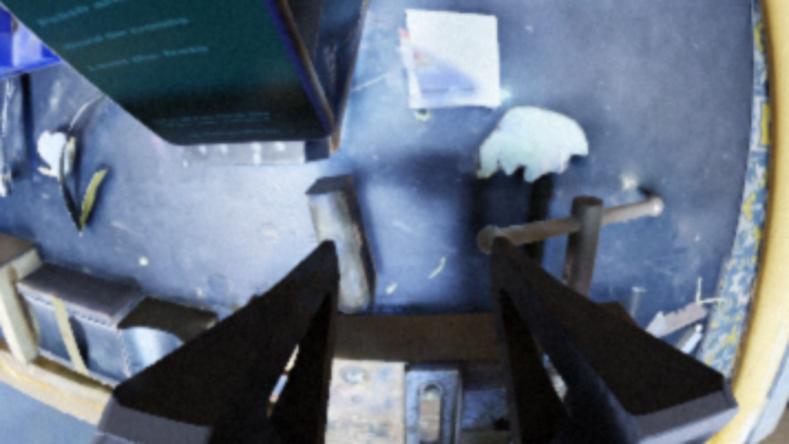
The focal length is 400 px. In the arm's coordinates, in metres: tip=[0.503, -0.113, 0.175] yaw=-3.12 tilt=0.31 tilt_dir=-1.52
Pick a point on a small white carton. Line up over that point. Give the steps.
Small white carton: pixel (474, 76)
Going straight down, the gripper lands at: (413, 174)
Offset right in the image ≈ 0.029 m
Offset up in the image ≈ 0.050 m
Image right, in the arm's axes = (cos(yaw), sin(yaw)) = (cos(-3.12), sin(-3.12)) = (-1.000, -0.022)
Image up, in the arm's axes = (-sin(yaw), cos(yaw)) = (0.022, -1.000)
Move = offset right * image right + offset up * image up = 0.029 * (-1.000, -0.022) + 0.050 * (0.022, -1.000) = (-0.028, -0.051) m
Target = tip + move = (0.503, -0.113) + (-0.028, -0.051) = (0.475, -0.164) m
Distance to move = sqrt((-0.028)^2 + (-0.051)^2) = 0.058 m
Lined up before moving (within 0.02 m)? 0.058 >= 0.02, so no
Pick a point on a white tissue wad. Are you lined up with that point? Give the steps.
White tissue wad: pixel (524, 133)
Going straight down, the gripper lands at: (413, 174)
Offset right in the image ≈ 0.056 m
Offset up in the image ≈ 0.023 m
Image right, in the arm's axes = (cos(yaw), sin(yaw)) = (cos(-3.12), sin(-3.12)) = (-1.000, -0.022)
Image up, in the arm's axes = (-sin(yaw), cos(yaw)) = (0.022, -1.000)
Move = offset right * image right + offset up * image up = 0.056 * (-1.000, -0.022) + 0.023 * (0.022, -1.000) = (-0.055, -0.024) m
Target = tip + move = (0.503, -0.113) + (-0.055, -0.024) = (0.448, -0.137) m
Distance to move = sqrt((-0.055)^2 + (-0.024)^2) = 0.060 m
Lined up (within 0.02 m)? 0.060 >= 0.02, so no
